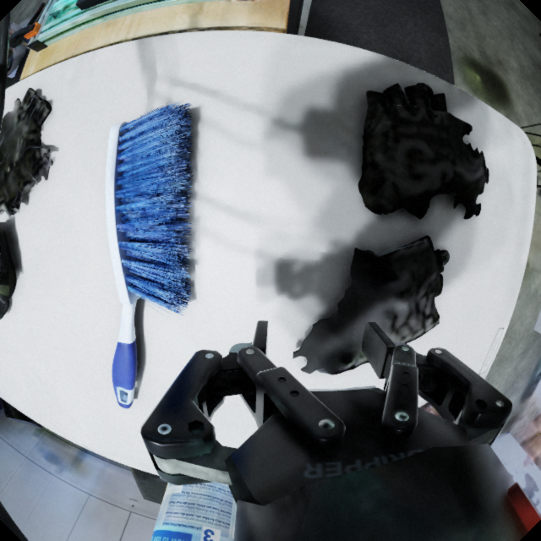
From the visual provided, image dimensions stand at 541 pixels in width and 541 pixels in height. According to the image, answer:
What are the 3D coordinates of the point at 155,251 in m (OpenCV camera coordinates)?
(-0.083, -0.014, 0.170)

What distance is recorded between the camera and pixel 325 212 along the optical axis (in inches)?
7.93

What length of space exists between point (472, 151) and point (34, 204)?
0.467 meters

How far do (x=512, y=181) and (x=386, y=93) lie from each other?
19.3 cm

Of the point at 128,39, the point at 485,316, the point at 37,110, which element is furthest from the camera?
the point at 128,39

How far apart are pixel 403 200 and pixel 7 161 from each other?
42.4cm

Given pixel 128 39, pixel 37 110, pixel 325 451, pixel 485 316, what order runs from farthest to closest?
1. pixel 128 39
2. pixel 485 316
3. pixel 37 110
4. pixel 325 451

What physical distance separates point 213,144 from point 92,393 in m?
0.337

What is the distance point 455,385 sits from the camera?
8.7 cm

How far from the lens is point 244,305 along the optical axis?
0.724 ft

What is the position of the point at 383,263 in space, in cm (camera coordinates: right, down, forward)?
(9.1, -0.6, 19.1)

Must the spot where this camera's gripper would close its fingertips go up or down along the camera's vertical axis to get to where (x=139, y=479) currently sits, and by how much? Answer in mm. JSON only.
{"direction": "down", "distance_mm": 1008}

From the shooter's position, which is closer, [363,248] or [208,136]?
[208,136]

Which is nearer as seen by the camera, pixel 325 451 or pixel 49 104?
pixel 325 451

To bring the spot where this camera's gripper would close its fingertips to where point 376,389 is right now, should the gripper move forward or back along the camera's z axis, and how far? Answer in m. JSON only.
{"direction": "back", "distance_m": 0.076}

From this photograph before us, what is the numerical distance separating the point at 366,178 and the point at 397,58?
1283 millimetres

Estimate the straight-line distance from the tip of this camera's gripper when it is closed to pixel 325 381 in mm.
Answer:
109

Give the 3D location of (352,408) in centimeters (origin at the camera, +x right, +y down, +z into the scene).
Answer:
(2.9, 4.9, 7.8)

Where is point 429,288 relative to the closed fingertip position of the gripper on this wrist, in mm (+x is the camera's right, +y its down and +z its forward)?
(115, -24, 33)

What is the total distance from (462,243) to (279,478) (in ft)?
0.860

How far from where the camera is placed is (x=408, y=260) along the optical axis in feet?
0.618

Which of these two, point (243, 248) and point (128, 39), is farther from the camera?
point (128, 39)

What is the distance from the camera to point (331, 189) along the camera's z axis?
0.646 ft

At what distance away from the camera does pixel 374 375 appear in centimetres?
24.1

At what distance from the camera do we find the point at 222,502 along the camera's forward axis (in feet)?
0.666

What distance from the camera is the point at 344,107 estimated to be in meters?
0.179

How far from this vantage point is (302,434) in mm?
64
